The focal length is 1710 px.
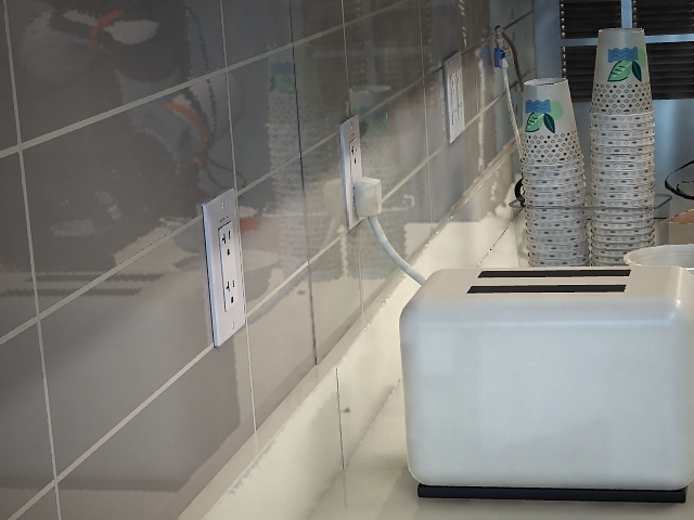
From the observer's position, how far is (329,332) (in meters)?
1.672

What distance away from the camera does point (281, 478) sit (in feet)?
4.712

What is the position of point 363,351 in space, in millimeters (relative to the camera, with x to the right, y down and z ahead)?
(17, 94, 1743)

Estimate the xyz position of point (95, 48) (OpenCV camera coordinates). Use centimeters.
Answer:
(-16.3, -13.7, 110.5)

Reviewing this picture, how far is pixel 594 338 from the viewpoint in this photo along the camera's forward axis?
1.469 meters

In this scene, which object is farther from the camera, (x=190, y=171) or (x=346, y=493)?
(x=346, y=493)

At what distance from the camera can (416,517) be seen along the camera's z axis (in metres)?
1.504

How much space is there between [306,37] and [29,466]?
70.8cm

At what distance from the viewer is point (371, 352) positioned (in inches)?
70.07

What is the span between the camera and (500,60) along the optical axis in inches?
105.60

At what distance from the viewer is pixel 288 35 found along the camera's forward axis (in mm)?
1551

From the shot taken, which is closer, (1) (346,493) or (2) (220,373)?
(2) (220,373)

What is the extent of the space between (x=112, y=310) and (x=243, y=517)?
275mm

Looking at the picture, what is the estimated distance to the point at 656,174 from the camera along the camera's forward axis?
8.907ft

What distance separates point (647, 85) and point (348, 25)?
0.655 m

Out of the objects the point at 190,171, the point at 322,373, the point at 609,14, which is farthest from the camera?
the point at 609,14

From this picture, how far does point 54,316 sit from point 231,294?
0.330 metres
